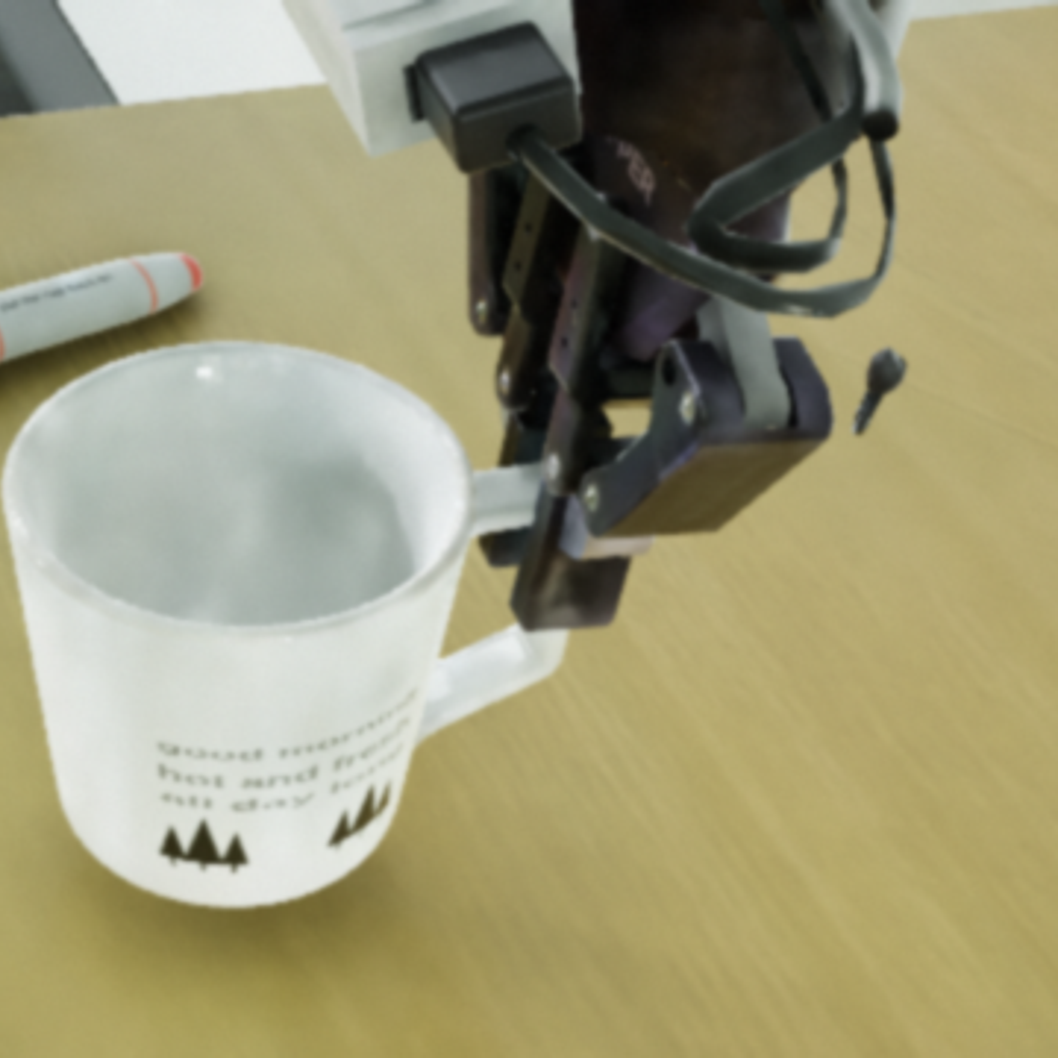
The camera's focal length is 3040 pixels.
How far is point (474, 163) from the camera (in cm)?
46.3
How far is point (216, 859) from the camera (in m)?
0.63
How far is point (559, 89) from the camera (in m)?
0.46
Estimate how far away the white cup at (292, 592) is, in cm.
64.1
